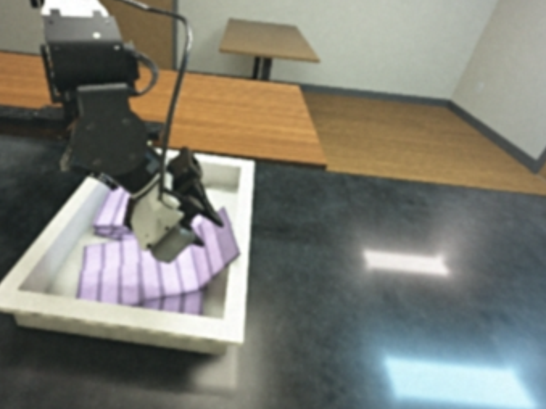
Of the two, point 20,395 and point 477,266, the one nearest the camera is point 20,395.
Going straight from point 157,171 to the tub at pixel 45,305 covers 0.19m.
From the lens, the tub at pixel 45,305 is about 0.34m away.
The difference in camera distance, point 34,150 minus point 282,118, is -0.37m.
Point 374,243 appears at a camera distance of 0.61m.
